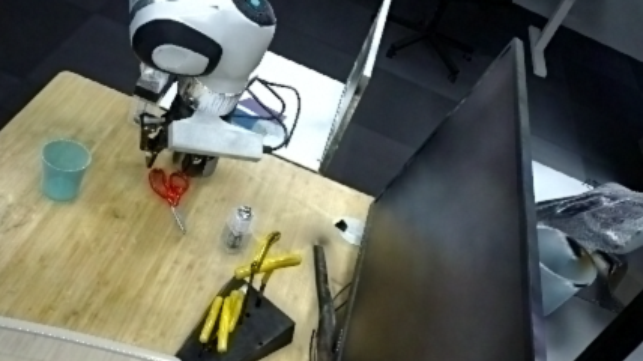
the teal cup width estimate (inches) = 3
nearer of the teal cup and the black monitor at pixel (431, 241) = black monitor
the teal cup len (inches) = 4
